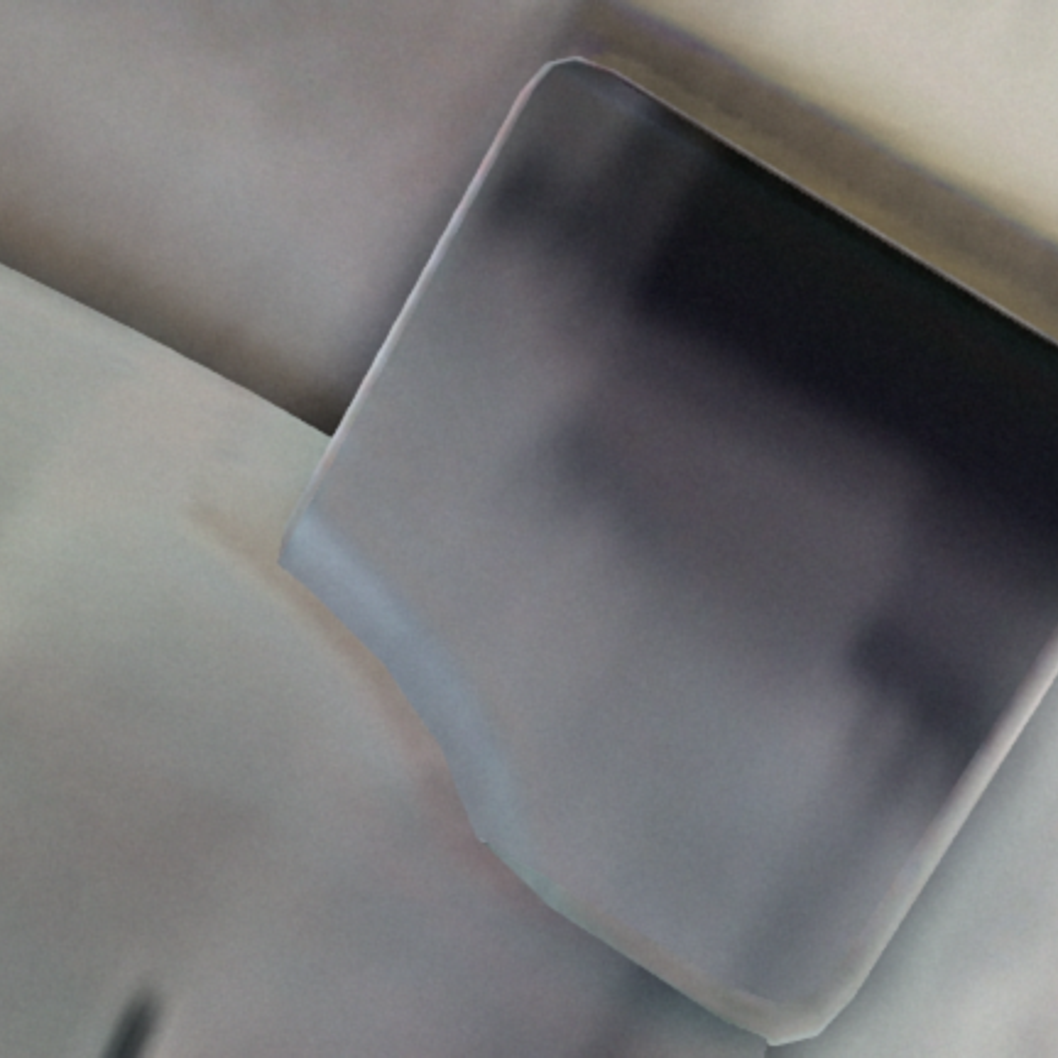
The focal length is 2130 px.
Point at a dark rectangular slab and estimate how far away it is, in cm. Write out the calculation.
Position in the image: (645, 515)
Edge pixels: (372, 363), (1008, 751)
Size in pixels = √((1008 − 372)² + (751 − 363)²) = 745 px
Real size ≈ 6.1 cm
Depth = focal length × real size / size in pixels = 2130 × 6.1 / 745 = 17.4 cm
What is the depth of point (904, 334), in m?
0.178
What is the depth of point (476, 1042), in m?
0.153
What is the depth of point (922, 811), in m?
0.161
